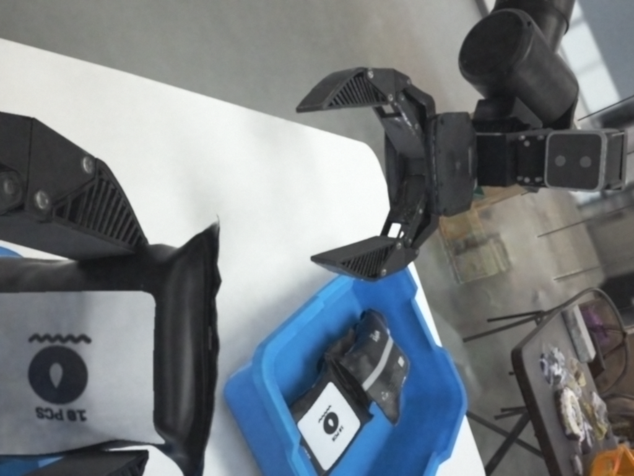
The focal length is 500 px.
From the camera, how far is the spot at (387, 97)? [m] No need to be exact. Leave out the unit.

0.34

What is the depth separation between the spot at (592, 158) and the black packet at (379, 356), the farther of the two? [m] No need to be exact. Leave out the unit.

0.20

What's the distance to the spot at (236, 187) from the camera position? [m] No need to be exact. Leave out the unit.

0.55

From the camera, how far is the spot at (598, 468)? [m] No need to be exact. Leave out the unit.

1.23

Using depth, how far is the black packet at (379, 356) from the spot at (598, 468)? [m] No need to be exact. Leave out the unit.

1.04

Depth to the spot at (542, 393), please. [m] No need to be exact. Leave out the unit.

1.22

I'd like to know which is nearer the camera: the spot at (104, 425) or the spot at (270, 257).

spot at (104, 425)

